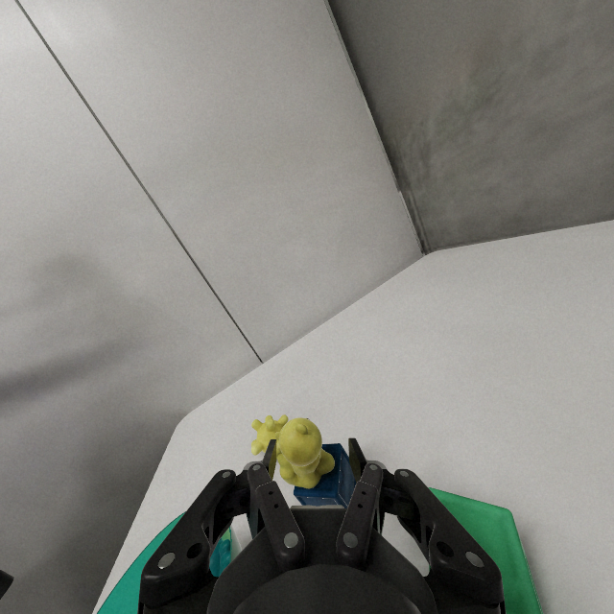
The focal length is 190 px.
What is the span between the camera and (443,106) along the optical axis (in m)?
0.610

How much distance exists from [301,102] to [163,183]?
531mm

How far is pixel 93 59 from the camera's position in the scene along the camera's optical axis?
0.476m

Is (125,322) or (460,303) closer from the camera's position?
(460,303)

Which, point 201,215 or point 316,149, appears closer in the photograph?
point 201,215

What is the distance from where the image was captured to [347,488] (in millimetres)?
222

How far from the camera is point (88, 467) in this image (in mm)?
565

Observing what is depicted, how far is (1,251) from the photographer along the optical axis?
0.460 m

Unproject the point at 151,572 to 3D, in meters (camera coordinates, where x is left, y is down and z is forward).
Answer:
(0.060, 0.101, 0.073)

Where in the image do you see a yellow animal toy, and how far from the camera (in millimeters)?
(304, 445), 183 millimeters

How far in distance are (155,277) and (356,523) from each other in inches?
27.52

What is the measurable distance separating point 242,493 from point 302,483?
0.127 meters

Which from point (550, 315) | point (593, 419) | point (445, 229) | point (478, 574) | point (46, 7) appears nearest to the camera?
point (478, 574)

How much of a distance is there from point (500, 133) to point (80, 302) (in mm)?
1262

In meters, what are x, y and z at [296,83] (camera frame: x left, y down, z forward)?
(0.034, -0.745, 0.636)

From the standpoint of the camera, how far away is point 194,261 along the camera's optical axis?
0.595m

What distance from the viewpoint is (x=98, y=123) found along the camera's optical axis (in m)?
0.491

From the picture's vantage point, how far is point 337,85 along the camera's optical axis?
0.681 metres
